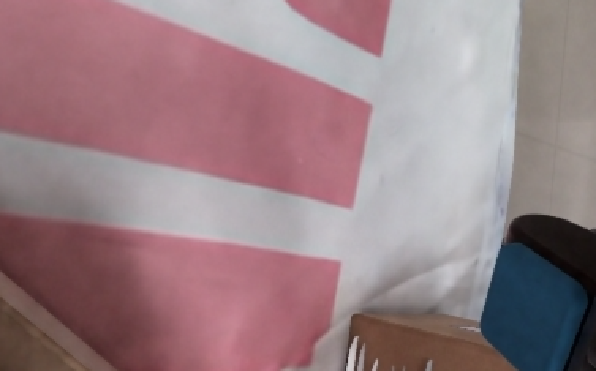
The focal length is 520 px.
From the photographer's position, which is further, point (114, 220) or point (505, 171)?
point (505, 171)

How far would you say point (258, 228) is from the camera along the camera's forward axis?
1.161ft

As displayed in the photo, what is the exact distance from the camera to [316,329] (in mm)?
378

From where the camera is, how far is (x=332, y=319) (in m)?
0.387

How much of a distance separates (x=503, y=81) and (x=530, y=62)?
94.1 cm

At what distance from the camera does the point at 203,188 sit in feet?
1.091

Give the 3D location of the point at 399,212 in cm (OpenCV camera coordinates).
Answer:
(8.4, 2.3, 42.8)

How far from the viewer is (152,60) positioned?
31.8cm

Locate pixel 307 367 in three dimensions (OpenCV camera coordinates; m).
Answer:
(0.007, 0.133, 0.373)

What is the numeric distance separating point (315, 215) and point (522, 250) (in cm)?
29.1

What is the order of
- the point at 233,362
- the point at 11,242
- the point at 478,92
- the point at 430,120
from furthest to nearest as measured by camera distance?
the point at 478,92
the point at 430,120
the point at 233,362
the point at 11,242

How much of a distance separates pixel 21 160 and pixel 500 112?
1.360 feet

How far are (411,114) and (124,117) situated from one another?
0.237 m

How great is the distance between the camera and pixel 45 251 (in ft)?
0.922

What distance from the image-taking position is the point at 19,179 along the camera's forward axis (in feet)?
0.905

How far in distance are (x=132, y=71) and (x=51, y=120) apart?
5.4 centimetres

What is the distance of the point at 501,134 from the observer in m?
0.506

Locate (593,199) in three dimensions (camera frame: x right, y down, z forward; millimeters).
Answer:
(862, 43, 1504)

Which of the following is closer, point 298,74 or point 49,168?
point 49,168

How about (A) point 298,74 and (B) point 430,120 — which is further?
(B) point 430,120

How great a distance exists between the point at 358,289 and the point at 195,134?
174mm

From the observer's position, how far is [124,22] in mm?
309

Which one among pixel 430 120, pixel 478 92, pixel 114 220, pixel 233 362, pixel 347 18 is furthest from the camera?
pixel 478 92
